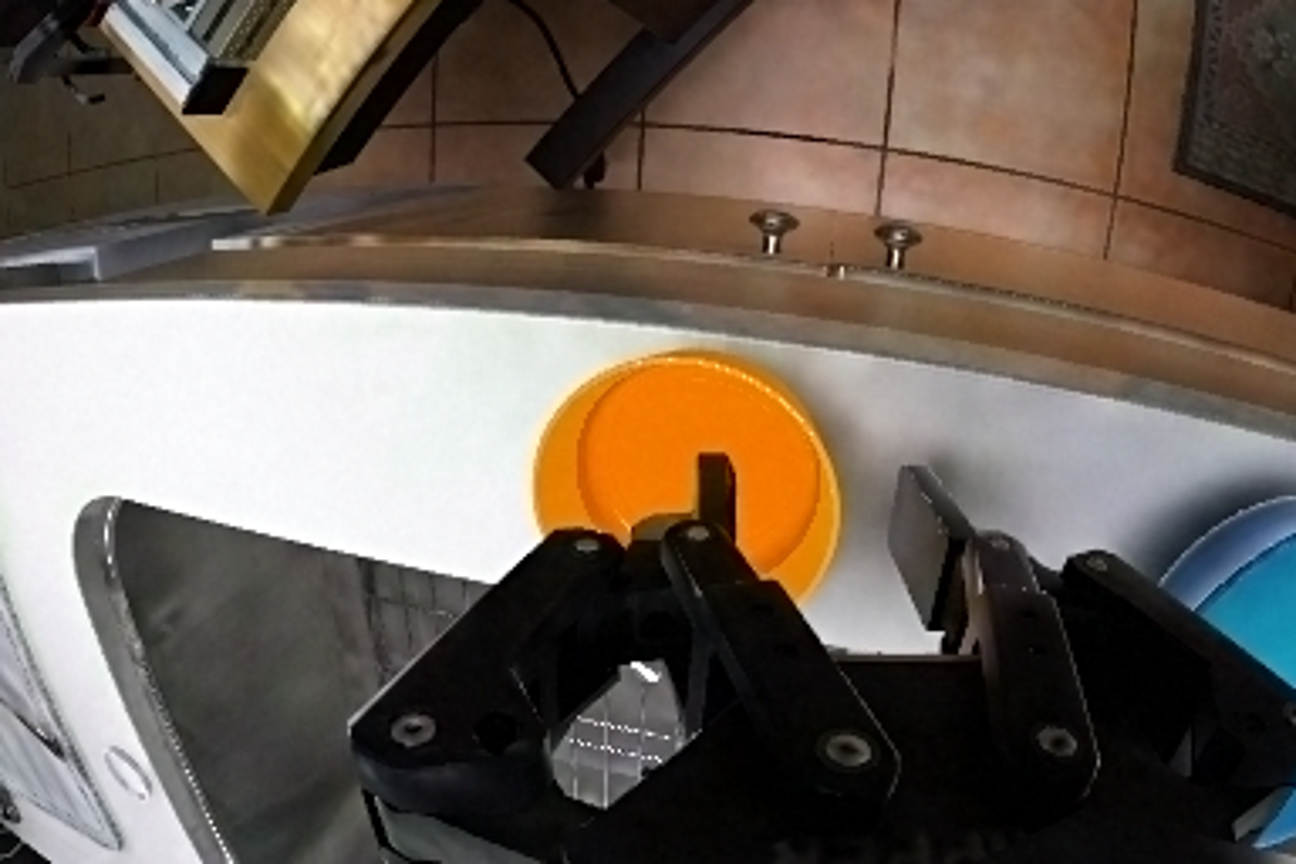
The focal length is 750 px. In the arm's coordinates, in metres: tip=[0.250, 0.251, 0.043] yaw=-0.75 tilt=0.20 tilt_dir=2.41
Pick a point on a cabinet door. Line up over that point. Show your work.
Cabinet door: at (892, 248)
Going straight down, the gripper lands at: (811, 470)
Gap right in the image ≈ 0.037 m
Gap up in the image ≈ 0.033 m
Image right, in the arm's axes = (cos(yaw), sin(yaw)) = (cos(-0.75), sin(-0.75)) = (0.732, -0.682)
Image up, in the arm's axes = (-sin(yaw), cos(yaw)) = (0.682, 0.732)
Move = gap right × image right + gap up × image up = 0.037 × (0.732, -0.682) + 0.033 × (0.682, 0.732) = (0.050, -0.001) m
New position = tip + move = (0.250, 0.251) + (0.050, -0.001) = (0.300, 0.250) m
Length of the move = √(0.050² + (-0.001)²) = 0.050 m
Already lined up (within 0.02 m)? 0.050 ≥ 0.02, so no
